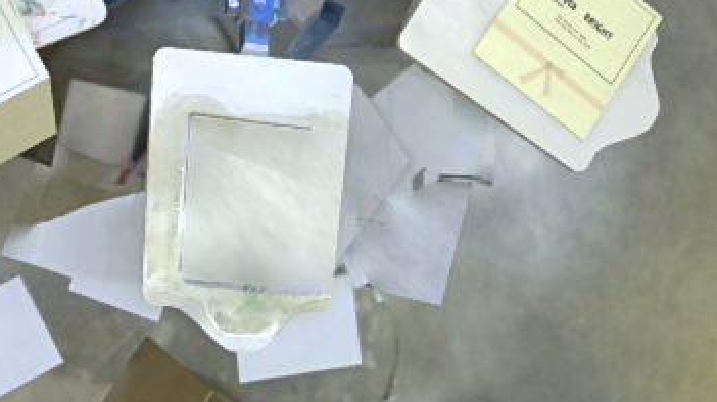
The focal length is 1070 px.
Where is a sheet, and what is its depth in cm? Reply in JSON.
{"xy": [68, 217], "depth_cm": 282.6}
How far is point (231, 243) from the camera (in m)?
1.987
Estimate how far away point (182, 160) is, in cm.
197.8
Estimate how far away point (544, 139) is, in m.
2.165
